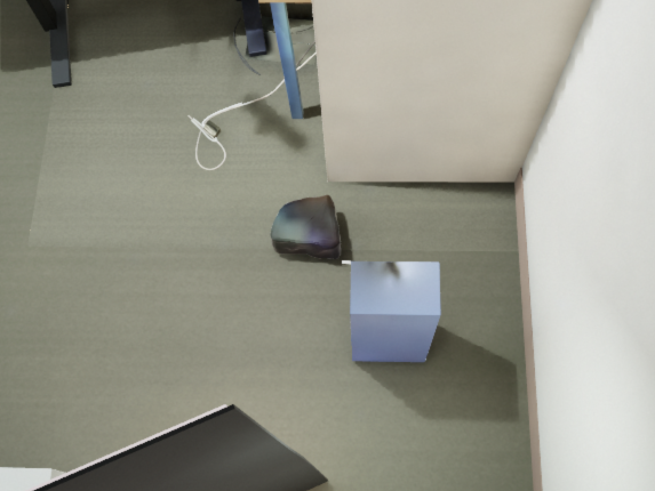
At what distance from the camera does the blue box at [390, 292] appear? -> About 219 cm
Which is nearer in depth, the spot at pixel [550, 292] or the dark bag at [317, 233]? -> The spot at pixel [550, 292]
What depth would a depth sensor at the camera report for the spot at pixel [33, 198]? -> About 297 cm
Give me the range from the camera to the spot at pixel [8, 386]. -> About 272 cm
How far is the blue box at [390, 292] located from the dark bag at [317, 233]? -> About 59 cm
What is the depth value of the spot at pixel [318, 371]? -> About 270 cm
